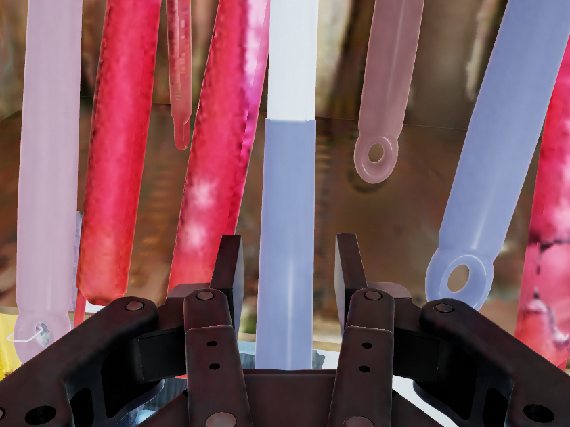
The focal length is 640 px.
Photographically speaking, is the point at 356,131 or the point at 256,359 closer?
the point at 256,359

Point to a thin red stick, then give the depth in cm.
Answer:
(179, 51), 35.9 cm

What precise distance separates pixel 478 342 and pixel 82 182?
0.872 ft

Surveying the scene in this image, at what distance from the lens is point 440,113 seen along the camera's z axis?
1.542 feet

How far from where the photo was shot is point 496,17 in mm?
436

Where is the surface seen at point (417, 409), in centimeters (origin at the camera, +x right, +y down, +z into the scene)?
(2.8, 4.1, 13.4)

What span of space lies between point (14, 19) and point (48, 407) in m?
0.384

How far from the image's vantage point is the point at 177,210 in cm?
33.4

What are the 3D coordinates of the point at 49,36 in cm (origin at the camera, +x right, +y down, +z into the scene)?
(-8.2, -6.2, 22.2)

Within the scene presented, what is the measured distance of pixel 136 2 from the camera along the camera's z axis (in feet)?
0.755

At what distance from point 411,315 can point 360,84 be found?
31.9 centimetres

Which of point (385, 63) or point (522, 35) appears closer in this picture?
point (522, 35)

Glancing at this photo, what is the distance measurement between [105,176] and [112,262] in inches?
1.27

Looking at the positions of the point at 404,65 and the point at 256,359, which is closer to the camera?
the point at 256,359

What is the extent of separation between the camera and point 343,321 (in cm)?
18.7

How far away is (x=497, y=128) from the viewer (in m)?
0.189

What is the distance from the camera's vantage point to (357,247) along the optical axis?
0.204m

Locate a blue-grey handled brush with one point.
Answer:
(535, 9)

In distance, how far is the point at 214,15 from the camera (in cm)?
45.7
